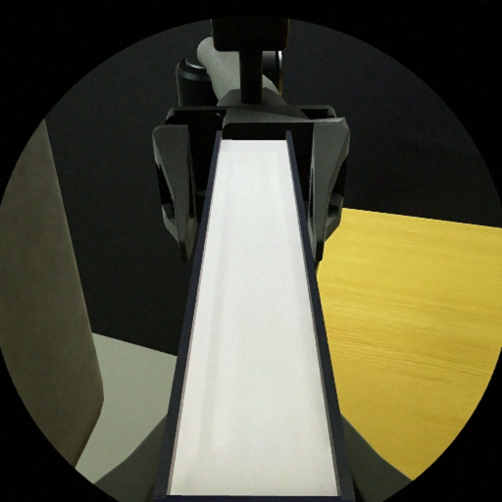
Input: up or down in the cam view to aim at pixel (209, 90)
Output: up
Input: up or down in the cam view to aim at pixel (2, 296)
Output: up
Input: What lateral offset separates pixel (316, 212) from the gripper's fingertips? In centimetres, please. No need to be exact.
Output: right 3 centimeters
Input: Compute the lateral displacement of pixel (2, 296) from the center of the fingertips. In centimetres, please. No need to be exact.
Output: left 7 centimeters
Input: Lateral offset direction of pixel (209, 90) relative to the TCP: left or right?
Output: left
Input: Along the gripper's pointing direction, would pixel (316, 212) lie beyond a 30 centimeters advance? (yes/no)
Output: no
